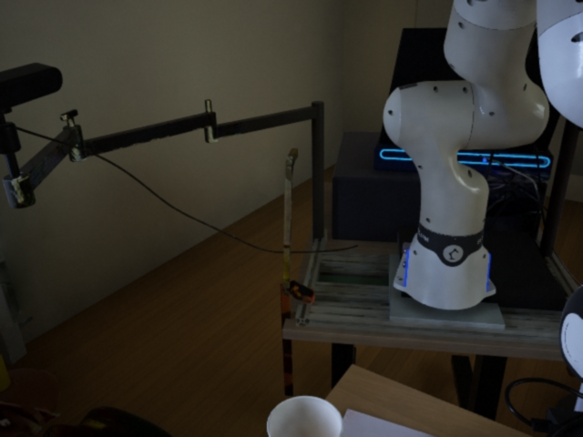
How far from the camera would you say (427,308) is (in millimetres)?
933

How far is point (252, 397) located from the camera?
1.78 m

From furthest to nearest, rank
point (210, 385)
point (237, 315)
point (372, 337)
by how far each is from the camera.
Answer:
point (237, 315), point (210, 385), point (372, 337)

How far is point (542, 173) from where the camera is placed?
1.13 m

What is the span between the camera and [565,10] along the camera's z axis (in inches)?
15.72

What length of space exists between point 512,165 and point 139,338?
1.62 meters

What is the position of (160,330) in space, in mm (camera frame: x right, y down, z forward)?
(-562, 480, 2151)

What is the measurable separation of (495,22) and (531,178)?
56.3 centimetres

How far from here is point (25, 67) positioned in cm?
57.4

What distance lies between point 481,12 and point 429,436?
1.877 feet

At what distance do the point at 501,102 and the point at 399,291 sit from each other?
0.42m

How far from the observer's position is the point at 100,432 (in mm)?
1440

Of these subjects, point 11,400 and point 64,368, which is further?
point 64,368

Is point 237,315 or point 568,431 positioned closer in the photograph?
point 568,431

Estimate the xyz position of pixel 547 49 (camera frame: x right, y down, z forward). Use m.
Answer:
(0.215, -0.142, 0.422)

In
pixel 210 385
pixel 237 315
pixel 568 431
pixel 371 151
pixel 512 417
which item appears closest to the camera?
pixel 568 431

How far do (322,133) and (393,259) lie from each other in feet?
1.05

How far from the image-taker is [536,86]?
2.515ft

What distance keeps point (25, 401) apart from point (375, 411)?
1.45 meters

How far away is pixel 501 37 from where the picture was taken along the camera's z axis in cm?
63.3

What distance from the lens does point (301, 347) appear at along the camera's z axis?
2.02m

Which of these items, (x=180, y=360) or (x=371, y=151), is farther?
(x=180, y=360)

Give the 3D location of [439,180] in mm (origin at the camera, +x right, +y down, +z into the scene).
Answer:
(241, -62, 815)
